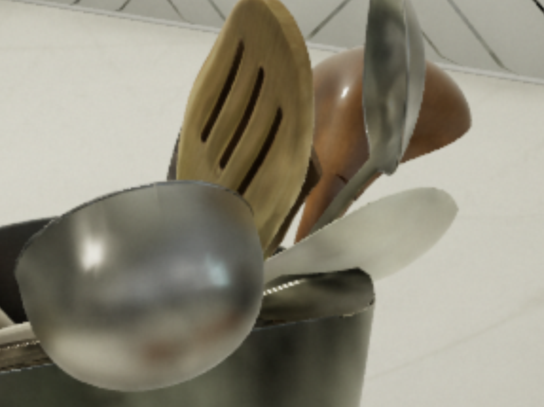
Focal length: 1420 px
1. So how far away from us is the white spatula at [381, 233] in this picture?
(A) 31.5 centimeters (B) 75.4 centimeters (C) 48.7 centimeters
C
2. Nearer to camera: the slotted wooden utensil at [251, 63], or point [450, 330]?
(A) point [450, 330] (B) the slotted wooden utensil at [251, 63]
B
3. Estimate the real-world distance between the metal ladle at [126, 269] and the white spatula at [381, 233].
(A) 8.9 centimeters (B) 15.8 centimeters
B
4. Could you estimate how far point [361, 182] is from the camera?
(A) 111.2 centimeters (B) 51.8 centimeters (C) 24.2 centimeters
B
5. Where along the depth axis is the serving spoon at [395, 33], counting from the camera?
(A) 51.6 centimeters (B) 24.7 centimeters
A
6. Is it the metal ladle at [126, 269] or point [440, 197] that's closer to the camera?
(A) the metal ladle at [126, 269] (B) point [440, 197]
A
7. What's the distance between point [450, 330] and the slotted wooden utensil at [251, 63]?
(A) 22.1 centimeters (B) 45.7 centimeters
B
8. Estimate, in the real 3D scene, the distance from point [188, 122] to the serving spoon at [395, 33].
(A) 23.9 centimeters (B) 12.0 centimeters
B
